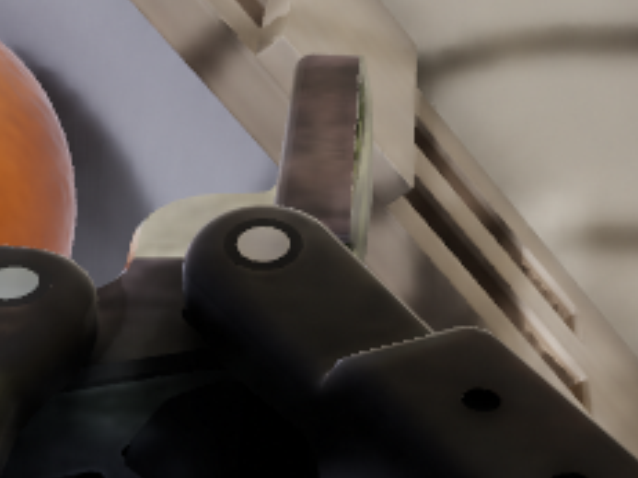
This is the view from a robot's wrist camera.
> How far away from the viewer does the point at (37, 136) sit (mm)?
243 millimetres
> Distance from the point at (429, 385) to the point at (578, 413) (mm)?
9 millimetres
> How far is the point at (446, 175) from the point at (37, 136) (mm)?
71 millimetres
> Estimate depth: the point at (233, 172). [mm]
289 millimetres
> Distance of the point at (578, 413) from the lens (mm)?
95 millimetres
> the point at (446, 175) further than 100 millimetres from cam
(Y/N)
Y
